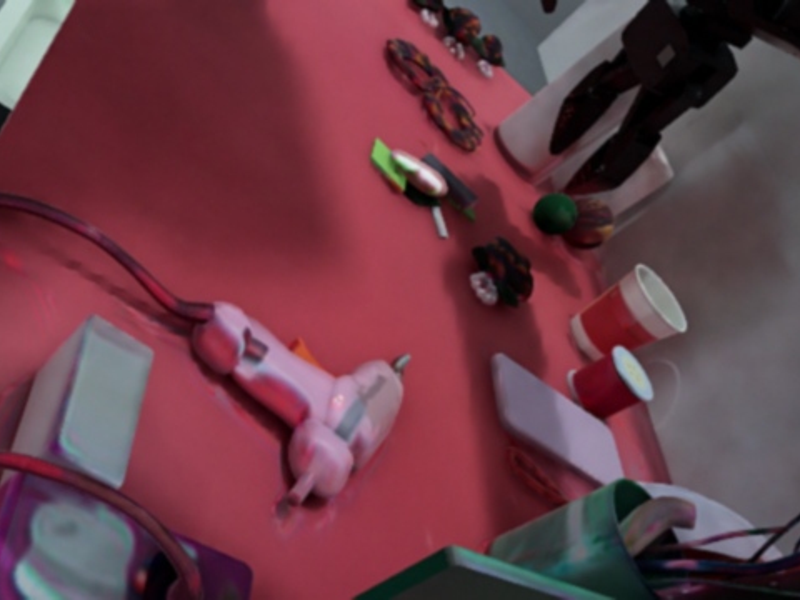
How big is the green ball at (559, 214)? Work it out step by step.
Physical size ≈ 4.5 cm
Edge pixels: (531, 214), (576, 214)
Size in pixels = 576 - 531 = 45 px
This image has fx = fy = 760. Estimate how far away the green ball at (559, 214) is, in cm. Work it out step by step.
Distance = focal length × physical size / size in pixels = 760 × 4.5 / 45 = 76.0 cm
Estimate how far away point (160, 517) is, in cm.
31.3
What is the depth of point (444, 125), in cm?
76.3
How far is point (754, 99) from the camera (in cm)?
80.6
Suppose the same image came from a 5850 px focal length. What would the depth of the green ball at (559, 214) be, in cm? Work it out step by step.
Distance = focal length × physical size / size in pixels = 5850 × 4.5 / 45 = 585.0 cm
